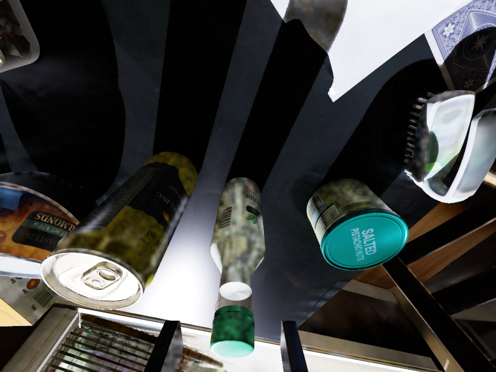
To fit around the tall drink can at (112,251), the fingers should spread 6cm.
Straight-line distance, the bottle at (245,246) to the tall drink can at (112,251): 9cm.
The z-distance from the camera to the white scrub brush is 17cm.
